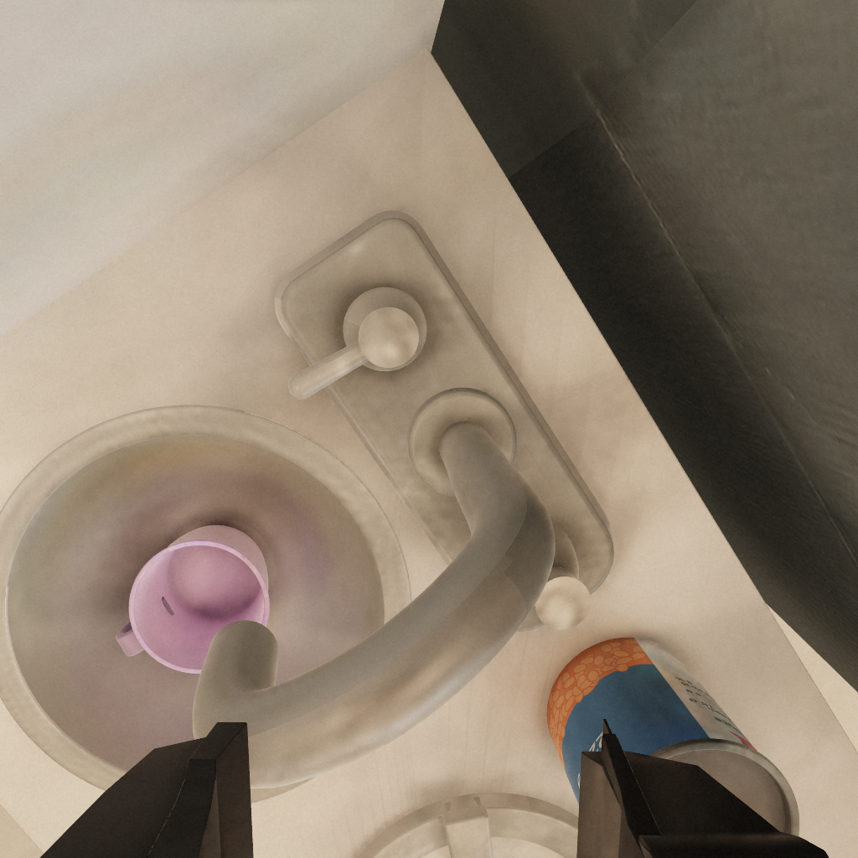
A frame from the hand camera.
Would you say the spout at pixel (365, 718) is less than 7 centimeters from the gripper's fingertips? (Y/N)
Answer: Y
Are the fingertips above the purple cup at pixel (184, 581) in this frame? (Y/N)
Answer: N
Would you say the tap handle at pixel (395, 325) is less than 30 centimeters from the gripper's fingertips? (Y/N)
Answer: Y
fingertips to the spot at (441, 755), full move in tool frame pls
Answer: right: 0.6 centimeters, down: 12.4 centimeters, forward: 20.0 centimeters
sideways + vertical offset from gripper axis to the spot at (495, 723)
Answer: right: 2.8 centimeters, down: 11.1 centimeters
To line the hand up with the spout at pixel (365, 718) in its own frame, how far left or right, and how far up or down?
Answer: left: 1.0 centimeters, down: 1.2 centimeters
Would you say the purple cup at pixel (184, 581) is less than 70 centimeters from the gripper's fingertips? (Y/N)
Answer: Y
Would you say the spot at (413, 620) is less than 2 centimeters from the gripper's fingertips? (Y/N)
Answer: N
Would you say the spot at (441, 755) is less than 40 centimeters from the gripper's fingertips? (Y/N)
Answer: Y
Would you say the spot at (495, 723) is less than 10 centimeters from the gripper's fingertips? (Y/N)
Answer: N
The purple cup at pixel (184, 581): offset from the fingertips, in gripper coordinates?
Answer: left: 10.6 centimeters, down: 6.7 centimeters, forward: 24.3 centimeters
